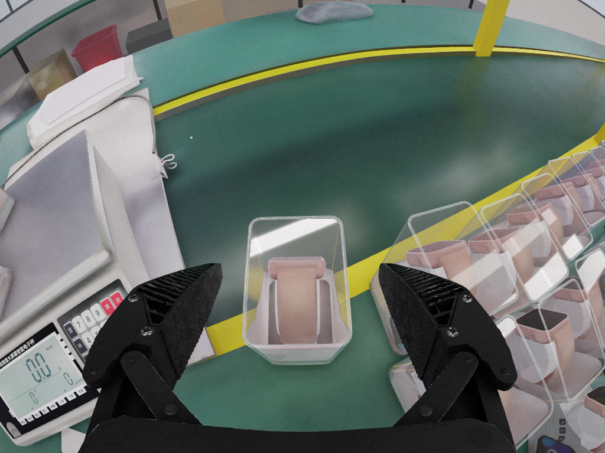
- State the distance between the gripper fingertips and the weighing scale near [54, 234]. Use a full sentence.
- The gap from the gripper tips to the weighing scale near [54, 234] is around 25.0cm.
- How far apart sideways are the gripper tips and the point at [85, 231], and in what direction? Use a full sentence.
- Lining my fingers up with the point at [85, 231] takes a sideways move of 19.8cm left.
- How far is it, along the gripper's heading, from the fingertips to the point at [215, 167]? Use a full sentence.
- Along where the gripper points, the separation between its tips and the point at [215, 167] is 26.7cm.
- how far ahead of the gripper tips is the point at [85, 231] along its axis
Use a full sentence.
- Projected onto the approach axis, the distance from the fingertips to the point at [85, 231] comes to 4.9cm.
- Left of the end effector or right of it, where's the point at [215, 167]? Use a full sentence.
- For alignment with the point at [215, 167], the direction of travel is left.
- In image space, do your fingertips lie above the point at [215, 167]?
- No.
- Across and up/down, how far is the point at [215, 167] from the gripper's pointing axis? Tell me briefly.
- It's 12.9cm left and 1.9cm up.
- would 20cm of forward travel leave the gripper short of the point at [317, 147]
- yes
